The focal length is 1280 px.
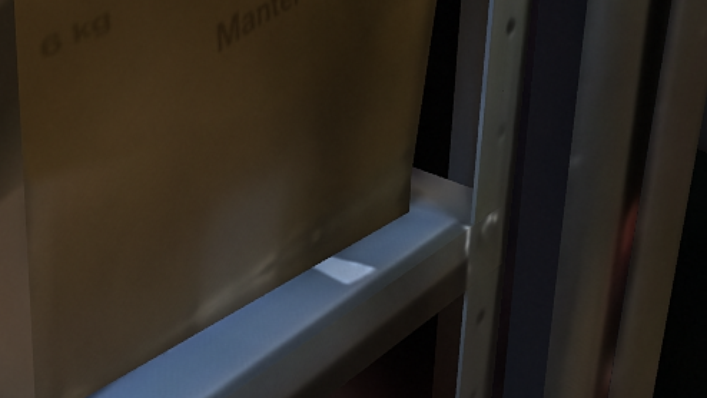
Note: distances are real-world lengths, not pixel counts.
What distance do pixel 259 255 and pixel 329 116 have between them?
0.060 meters

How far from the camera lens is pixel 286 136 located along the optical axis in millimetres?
482

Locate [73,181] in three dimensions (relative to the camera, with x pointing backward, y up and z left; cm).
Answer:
(-39.8, 0.5, 8.4)

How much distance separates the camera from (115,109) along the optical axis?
39.9cm

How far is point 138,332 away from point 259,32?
0.371ft

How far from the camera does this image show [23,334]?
0.414 m

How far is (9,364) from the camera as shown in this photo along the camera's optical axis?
1.398 feet

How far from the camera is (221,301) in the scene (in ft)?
1.613

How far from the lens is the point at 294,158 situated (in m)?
0.492

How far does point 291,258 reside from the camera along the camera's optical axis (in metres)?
0.520

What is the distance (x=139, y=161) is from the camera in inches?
16.49

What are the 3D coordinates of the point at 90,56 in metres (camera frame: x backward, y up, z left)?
(-0.382, 0.041, 0.076)

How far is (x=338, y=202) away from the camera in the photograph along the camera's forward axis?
533 mm

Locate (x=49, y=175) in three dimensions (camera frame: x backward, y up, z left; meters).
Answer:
(-0.388, 0.007, 0.089)

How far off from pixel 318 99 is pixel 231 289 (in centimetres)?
8.0
